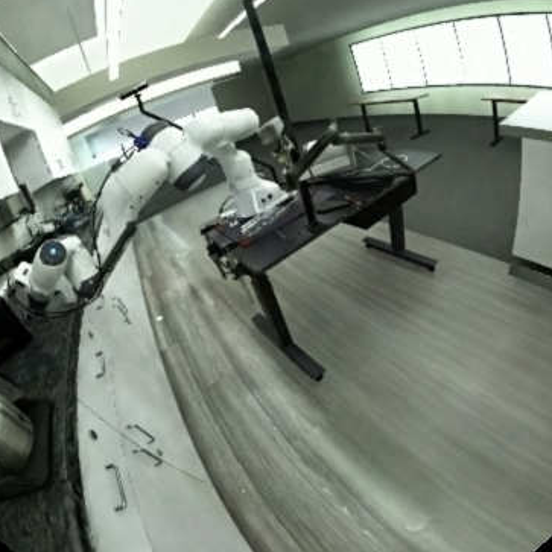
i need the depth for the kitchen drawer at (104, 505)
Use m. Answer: roughly 0.320 m
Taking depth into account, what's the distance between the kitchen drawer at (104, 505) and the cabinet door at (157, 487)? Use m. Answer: roughly 0.257 m
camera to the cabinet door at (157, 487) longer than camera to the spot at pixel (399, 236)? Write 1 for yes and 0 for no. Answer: 0
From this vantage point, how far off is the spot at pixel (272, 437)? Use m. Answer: roughly 1.131 m
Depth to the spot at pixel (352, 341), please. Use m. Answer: roughly 1.439 m
